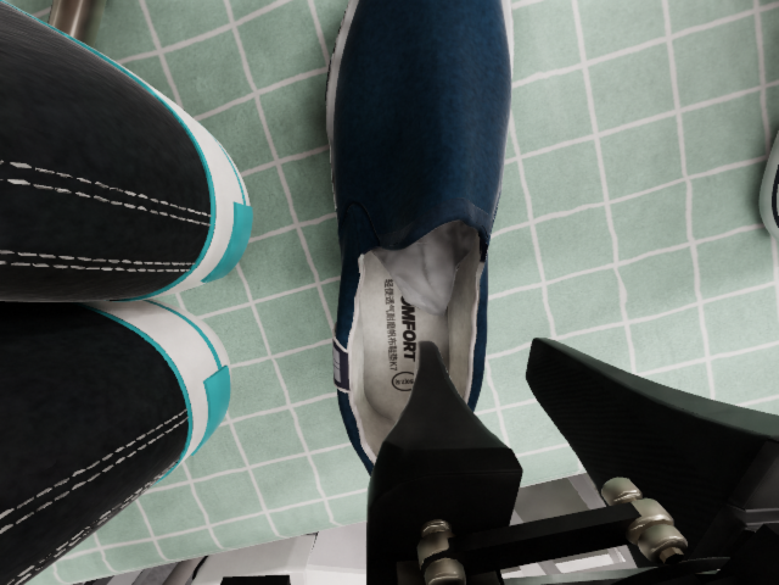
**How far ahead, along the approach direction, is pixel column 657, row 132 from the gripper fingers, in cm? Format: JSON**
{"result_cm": 7.9}

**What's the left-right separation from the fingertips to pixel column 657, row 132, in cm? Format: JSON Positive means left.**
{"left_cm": -12.6}

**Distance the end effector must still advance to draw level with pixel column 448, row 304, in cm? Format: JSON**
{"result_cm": 4.6}

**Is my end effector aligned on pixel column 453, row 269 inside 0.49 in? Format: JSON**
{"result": false}

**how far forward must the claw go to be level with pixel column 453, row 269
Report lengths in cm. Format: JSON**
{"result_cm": 3.2}

